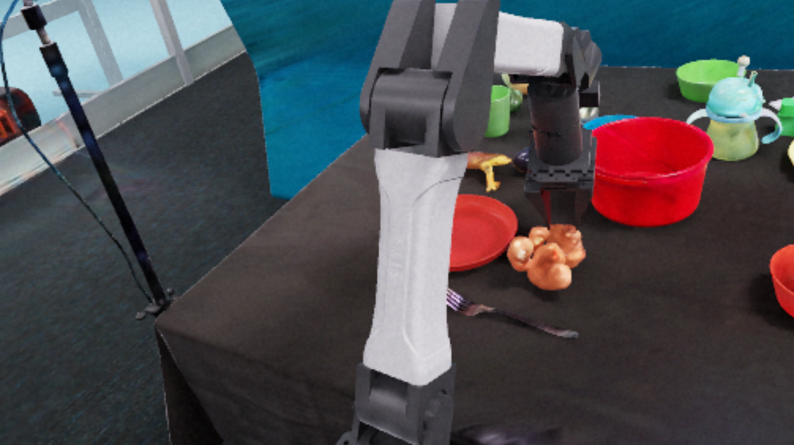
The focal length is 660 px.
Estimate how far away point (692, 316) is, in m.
0.775
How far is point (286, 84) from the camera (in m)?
2.007
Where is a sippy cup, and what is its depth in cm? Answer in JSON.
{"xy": [731, 139], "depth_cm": 101.5}
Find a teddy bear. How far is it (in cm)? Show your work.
Position in the image: (565, 254)
Edges: (511, 263), (585, 252)
Span in the image = √((585 - 511)² + (263 - 252)²) = 75 px
True span ≈ 9.5 cm
Distance from the camera = focal length × true span / span in the image = 660 × 9.5 / 75 = 83.6 cm
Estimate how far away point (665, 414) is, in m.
0.669
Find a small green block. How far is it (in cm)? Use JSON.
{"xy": [793, 120], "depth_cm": 105.2}
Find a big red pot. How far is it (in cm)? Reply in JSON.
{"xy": [659, 168], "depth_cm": 103.0}
